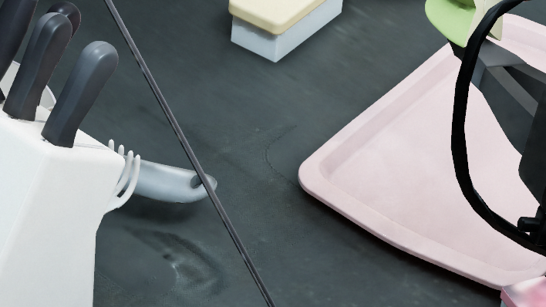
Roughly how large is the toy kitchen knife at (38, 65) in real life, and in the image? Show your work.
True span ≈ 5.3 cm
Opposite edges: (17, 119), (60, 13)
Span in the image = √((60 - 17)² + (119 - 13)²) = 114 px
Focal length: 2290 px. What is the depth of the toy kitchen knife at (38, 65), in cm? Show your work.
Distance from the camera = focal length · true span / span in the image = 2290 · 5.3 / 114 = 106.5 cm
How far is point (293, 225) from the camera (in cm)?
122.1
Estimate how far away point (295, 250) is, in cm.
120.6
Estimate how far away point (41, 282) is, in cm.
108.5
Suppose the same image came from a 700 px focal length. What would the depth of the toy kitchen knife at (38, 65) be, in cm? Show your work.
Distance from the camera = focal length · true span / span in the image = 700 · 5.3 / 114 = 32.5 cm
